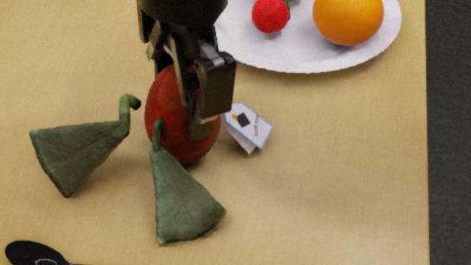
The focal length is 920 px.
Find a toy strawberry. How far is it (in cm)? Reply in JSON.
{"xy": [269, 18], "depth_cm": 95.7}
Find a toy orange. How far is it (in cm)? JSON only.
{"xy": [337, 19], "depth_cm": 93.2}
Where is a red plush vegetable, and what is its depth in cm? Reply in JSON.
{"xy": [176, 210], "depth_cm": 77.6}
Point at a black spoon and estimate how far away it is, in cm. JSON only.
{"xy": [40, 256], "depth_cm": 75.8}
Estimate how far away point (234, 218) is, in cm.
79.6
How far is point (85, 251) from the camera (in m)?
0.769
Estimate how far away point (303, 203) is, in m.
0.810
